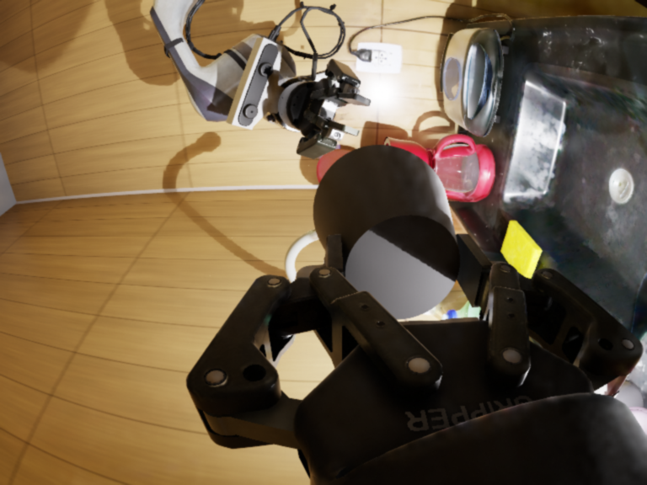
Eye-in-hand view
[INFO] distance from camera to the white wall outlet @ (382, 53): 716 mm
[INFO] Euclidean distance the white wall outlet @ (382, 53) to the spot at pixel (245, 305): 801 mm
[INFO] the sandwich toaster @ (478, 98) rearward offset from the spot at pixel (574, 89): 177 mm
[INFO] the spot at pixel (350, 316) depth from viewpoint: 91 mm
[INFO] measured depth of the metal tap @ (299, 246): 444 mm
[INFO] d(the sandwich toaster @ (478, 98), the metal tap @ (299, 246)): 495 mm
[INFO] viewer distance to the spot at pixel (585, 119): 453 mm
